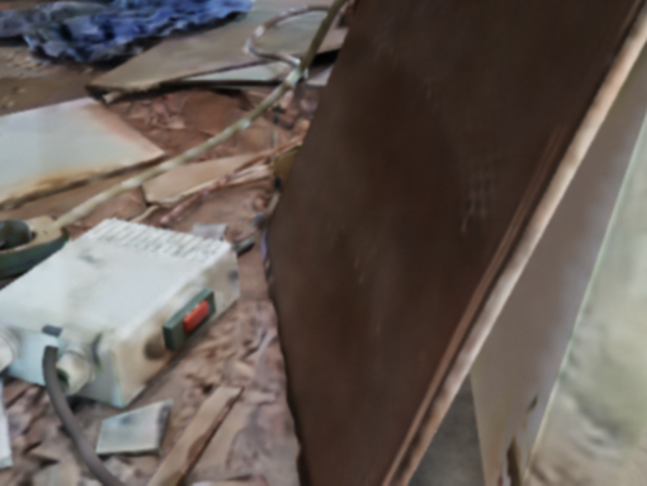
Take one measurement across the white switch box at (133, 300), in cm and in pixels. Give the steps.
Actual size ≈ 18.0 cm
Endpoints: (18, 378), (223, 240)
Apparent size = √((223 - 18)² + (378 - 240)²) = 247 px
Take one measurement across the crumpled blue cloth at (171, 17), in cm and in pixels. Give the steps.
Actual size ≈ 32.7 cm
Endpoints: (24, 38), (251, 6)
Apparent size = √((251 - 24)² + (38 - 6)²) = 229 px
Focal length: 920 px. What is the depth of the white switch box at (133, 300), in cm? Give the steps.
Distance = focal length · actual size / apparent size = 920 · 18.0 / 247 = 67.0 cm
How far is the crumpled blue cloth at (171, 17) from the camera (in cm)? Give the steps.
Distance = focal length · actual size / apparent size = 920 · 32.7 / 229 = 131.4 cm
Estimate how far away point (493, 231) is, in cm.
43.8
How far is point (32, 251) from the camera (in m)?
0.755
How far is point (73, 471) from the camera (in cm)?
58.2
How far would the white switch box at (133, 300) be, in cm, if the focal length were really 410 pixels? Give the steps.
Distance = focal length · actual size / apparent size = 410 · 18.0 / 247 = 29.9 cm
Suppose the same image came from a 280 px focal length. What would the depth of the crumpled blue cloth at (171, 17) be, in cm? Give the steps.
Distance = focal length · actual size / apparent size = 280 · 32.7 / 229 = 40.0 cm
